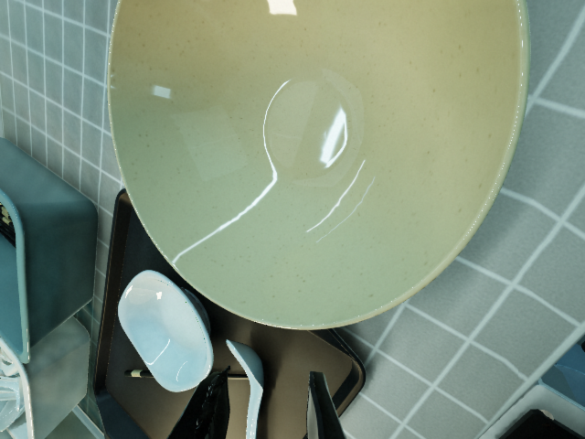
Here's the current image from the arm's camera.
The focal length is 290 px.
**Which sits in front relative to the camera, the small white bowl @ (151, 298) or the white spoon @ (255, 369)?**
white spoon

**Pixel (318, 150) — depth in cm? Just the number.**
20.4

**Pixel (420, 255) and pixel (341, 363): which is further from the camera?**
pixel (341, 363)

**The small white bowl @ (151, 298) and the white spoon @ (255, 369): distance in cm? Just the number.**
15.5

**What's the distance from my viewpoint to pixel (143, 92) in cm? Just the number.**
19.5

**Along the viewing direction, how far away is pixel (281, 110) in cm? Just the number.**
21.0

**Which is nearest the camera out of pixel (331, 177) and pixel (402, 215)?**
pixel (402, 215)

